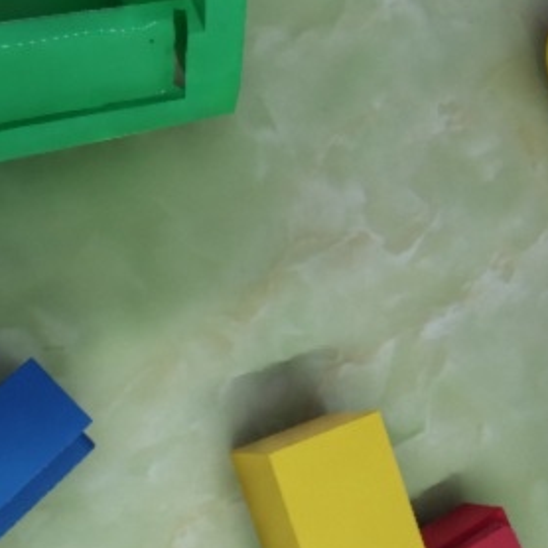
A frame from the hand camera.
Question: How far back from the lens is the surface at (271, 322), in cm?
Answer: approximately 23.5 cm

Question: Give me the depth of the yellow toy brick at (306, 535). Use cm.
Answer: approximately 19.3 cm

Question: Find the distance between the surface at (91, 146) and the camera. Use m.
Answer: approximately 0.226 m

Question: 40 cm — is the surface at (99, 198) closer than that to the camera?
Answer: yes

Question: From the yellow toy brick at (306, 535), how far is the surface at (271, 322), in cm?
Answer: approximately 6.4 cm

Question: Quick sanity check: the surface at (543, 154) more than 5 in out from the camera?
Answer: yes

